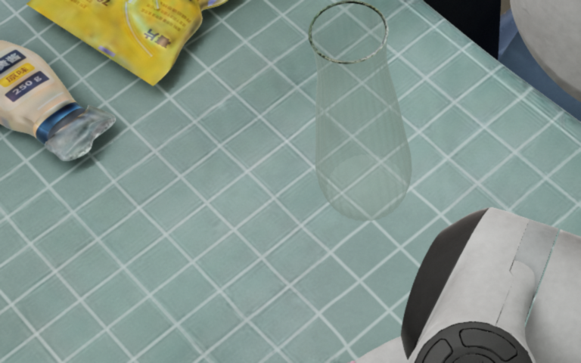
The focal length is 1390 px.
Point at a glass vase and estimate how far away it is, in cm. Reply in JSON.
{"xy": [348, 144], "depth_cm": 115.1}
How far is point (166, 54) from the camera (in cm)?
134.3
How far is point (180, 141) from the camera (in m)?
1.319
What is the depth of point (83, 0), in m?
1.385
